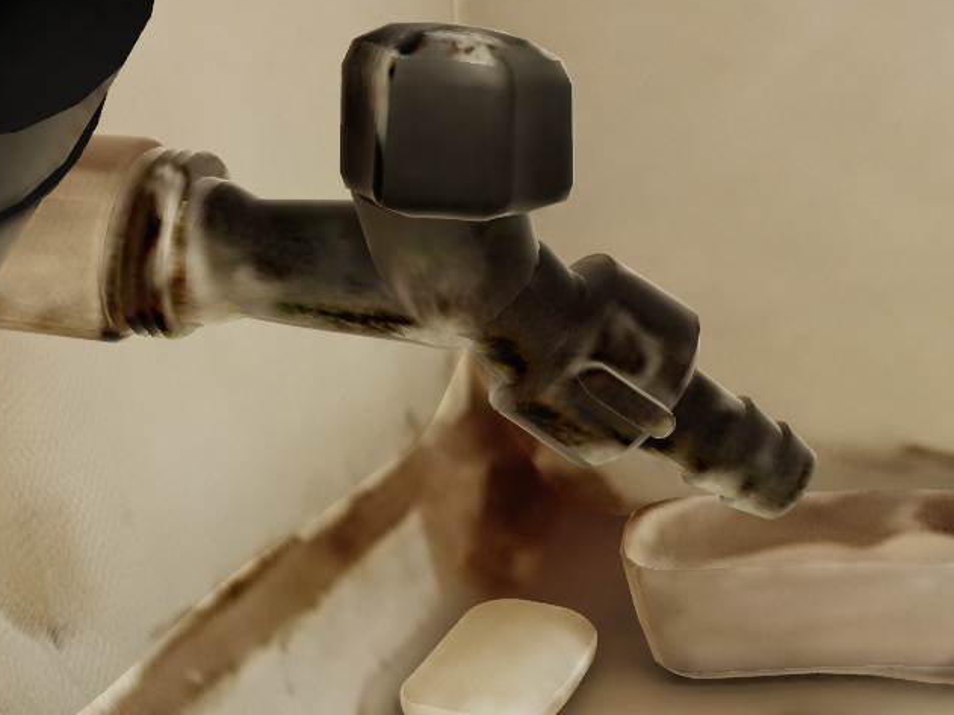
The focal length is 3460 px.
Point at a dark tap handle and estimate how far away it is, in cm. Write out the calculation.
Position in the image: (469, 144)
Edges: (340, 121), (572, 121)
Size in pixels = 572 - 340 = 232 px
Physical size ≈ 3.0 cm
Depth = focal length * physical size / size in pixels = 3460 * 3.0 / 232 = 44.7 cm
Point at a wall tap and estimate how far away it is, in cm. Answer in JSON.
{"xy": [161, 239], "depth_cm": 46.7}
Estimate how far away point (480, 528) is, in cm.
85.8
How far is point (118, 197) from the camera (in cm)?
47.1
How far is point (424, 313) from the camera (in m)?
0.455
